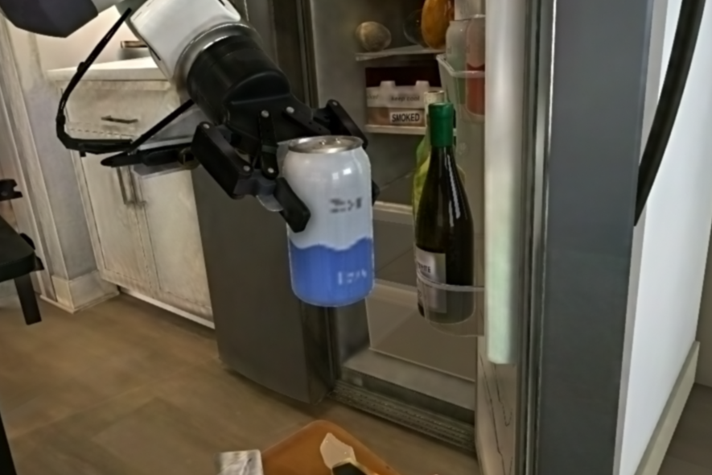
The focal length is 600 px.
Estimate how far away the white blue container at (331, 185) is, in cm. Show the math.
True size: about 12.7 cm
Edges: (325, 136), (332, 306)
Apparent size = sqrt((332 - 325)^2 + (306 - 136)^2) = 170 px
Distance from the camera = focal length * true size / apparent size = 600 * 12.7 / 170 = 44.8 cm
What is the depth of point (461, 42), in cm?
83.5
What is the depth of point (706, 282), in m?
1.56
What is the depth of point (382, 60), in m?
1.59
